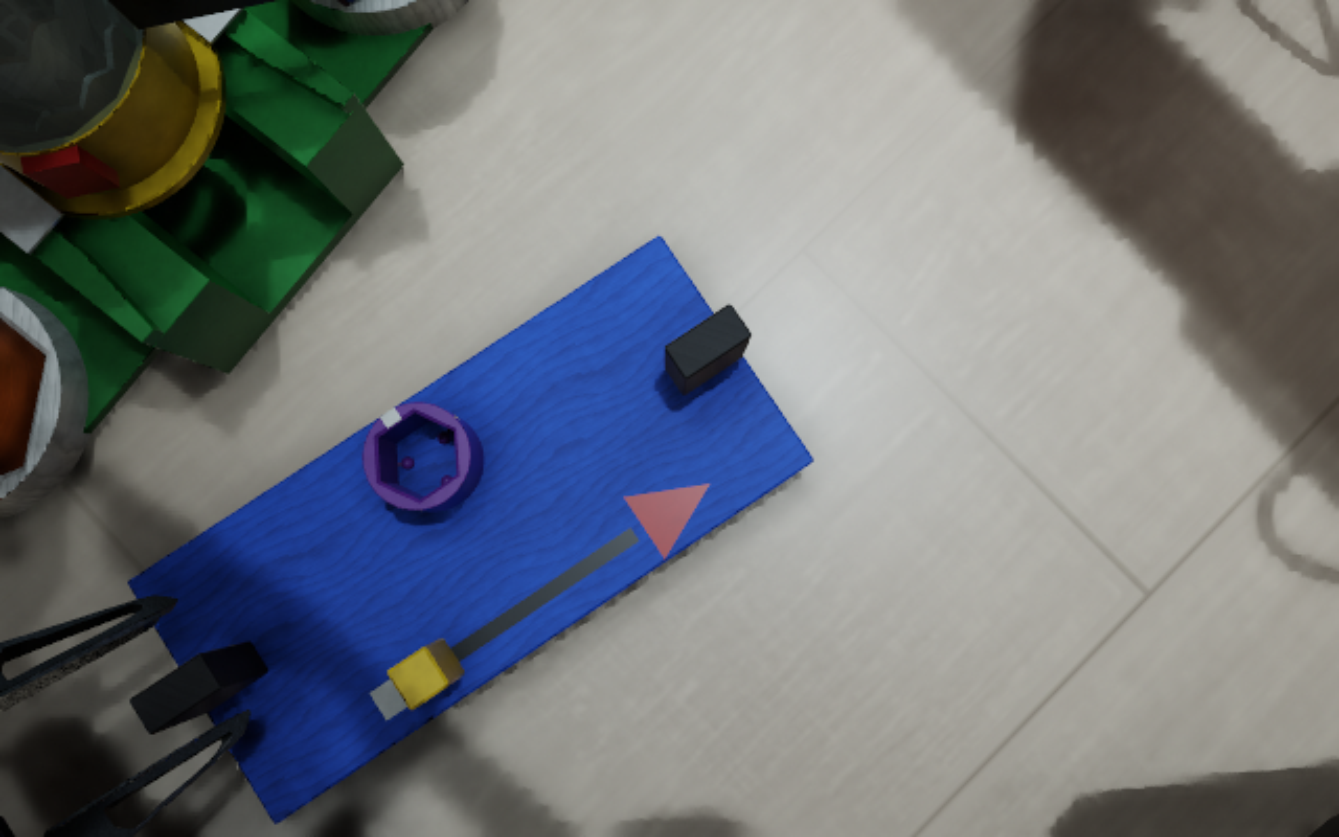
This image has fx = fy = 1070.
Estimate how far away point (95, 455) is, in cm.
43.4
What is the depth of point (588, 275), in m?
0.442
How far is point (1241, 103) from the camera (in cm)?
45.1
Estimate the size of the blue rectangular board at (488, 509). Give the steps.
Real span ~ 24.0 cm
Edge pixels: (159, 732), (750, 332)
Apparent span = sqrt((750 - 159)**2 + (732 - 332)**2) = 714 px
